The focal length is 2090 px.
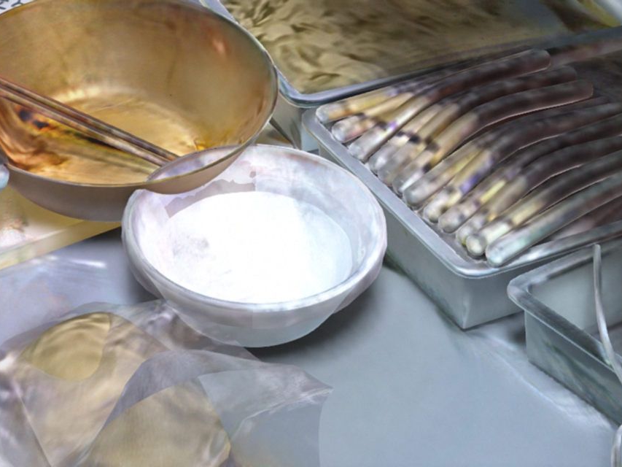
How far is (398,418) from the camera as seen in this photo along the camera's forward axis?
1.282 meters

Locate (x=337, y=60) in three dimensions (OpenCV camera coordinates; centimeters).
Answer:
(1.9, -12.2, 148.0)

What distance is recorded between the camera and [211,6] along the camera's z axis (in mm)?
1519

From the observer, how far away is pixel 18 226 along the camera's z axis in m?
1.384

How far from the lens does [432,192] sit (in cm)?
134.6

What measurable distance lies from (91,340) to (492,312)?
0.262 metres

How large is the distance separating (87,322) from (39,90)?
0.250 m

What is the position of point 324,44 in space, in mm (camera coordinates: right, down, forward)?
(9, -135, 1491)

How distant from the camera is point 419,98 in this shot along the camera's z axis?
1.406 metres

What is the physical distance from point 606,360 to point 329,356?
0.182 meters

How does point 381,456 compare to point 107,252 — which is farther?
point 107,252

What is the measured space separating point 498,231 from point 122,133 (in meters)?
0.277

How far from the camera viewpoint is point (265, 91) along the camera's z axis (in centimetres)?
142.5

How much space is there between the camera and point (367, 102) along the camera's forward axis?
140.8 centimetres

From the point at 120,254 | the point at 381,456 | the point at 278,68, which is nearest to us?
the point at 381,456

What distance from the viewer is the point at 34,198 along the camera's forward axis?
1.363 m

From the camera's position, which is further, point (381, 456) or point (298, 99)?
point (298, 99)

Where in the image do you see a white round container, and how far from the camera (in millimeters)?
(210, 255), 1369 millimeters
